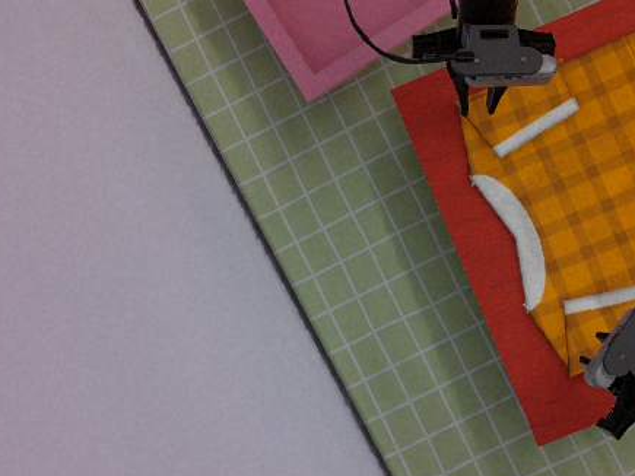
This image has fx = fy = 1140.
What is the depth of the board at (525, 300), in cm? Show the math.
Physical size ≈ 43.1 cm
Edge pixels: (431, 73), (580, 430)
Apparent size = √((580 - 431)² + (430 - 73)²) = 387 px
Depth = focal length × physical size / apparent size = 1140 × 43.1 / 387 = 127.0 cm
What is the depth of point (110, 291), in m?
0.671
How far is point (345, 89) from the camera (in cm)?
136.3
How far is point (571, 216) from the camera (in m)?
1.255
